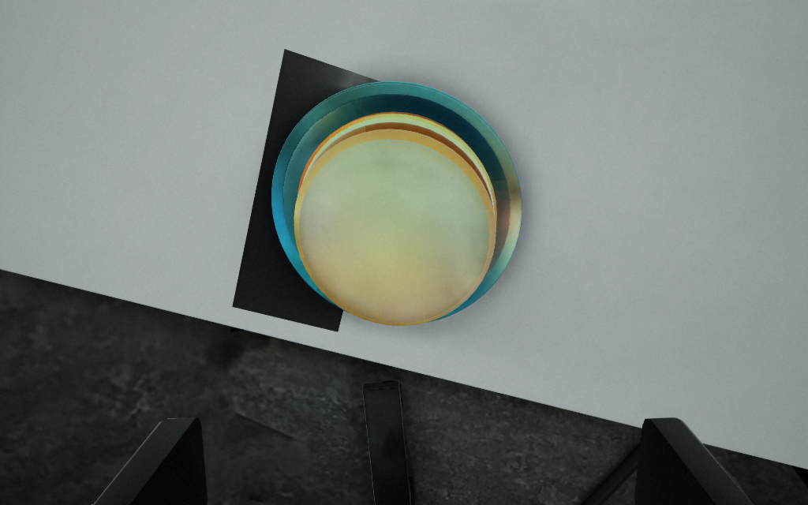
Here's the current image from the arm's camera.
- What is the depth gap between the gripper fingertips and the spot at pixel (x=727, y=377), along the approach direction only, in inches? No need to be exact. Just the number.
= 5
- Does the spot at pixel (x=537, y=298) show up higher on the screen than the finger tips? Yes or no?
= Yes.
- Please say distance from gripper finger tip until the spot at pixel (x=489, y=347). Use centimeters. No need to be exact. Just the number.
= 13
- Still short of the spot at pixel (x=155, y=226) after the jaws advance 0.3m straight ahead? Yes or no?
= No.
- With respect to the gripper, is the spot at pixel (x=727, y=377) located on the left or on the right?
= right
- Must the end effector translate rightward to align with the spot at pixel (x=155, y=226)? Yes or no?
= No.
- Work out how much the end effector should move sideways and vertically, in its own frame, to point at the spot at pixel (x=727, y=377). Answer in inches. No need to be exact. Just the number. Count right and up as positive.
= 6, -2
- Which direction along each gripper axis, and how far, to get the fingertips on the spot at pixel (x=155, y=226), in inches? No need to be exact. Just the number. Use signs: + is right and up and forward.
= -4, 1, 5
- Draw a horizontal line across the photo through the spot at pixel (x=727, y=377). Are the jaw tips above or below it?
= Below.
